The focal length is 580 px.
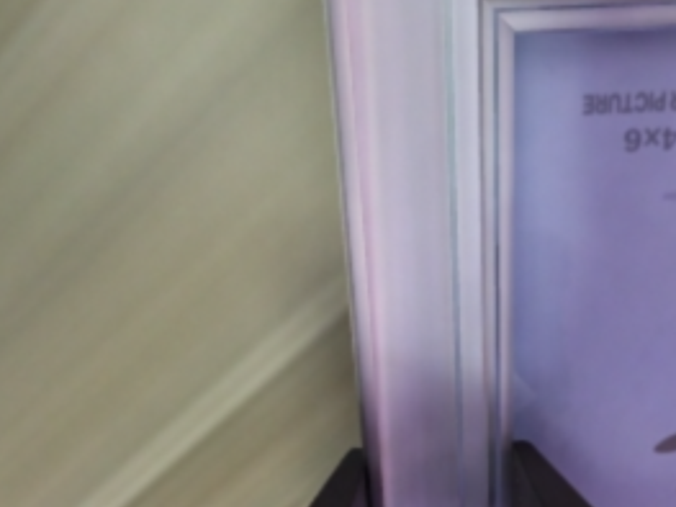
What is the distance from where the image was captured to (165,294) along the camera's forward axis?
0.455 feet

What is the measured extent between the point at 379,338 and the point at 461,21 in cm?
4.7

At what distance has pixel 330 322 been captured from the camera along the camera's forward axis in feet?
0.445

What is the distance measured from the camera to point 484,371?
0.095m

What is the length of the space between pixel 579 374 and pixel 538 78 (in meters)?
0.051

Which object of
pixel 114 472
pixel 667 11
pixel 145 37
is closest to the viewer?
pixel 667 11

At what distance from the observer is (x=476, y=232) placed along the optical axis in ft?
0.287

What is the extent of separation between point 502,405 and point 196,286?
7.4cm

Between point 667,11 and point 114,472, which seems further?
point 114,472

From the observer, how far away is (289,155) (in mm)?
126

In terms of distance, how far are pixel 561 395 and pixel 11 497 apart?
5.55 inches

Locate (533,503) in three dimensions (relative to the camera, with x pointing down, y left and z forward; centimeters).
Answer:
(3.6, -2.9, 8.0)

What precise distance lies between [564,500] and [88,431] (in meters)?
0.119

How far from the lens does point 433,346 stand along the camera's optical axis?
9.4 cm

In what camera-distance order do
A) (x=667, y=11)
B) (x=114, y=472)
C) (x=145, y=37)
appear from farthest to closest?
(x=114, y=472) → (x=145, y=37) → (x=667, y=11)

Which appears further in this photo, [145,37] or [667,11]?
[145,37]

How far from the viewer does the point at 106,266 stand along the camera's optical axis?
139 millimetres

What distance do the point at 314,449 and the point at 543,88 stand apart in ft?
0.334

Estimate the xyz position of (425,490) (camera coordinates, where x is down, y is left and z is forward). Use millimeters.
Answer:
(42, -16, 101)

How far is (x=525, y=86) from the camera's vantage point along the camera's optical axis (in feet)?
0.281

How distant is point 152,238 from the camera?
5.32 inches

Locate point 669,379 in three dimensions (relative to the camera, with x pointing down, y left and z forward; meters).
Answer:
(0.023, -0.059, 0.096)
